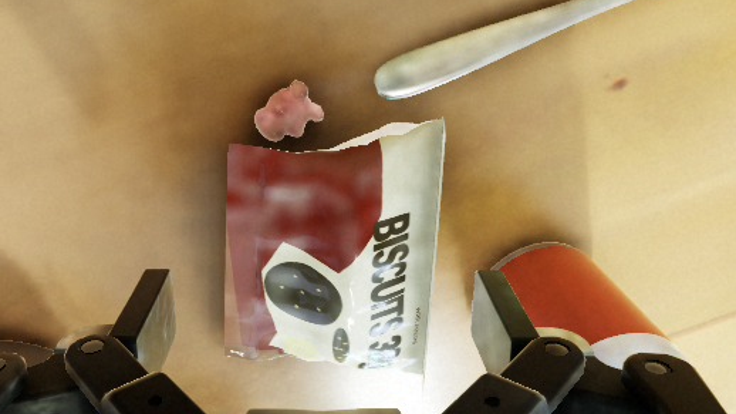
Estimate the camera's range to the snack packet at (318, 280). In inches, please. Roughly 8.0 inches.
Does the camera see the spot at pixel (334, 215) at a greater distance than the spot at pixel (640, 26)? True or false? false
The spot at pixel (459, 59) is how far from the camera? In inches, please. It's roughly 8.2 inches from the lens.
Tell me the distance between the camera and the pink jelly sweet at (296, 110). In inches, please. About 7.9 inches.
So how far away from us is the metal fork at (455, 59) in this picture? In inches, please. The camera is 8.2 inches from the metal fork at (455, 59).
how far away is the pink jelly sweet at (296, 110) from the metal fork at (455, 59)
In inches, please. The distance is about 2.1 inches.
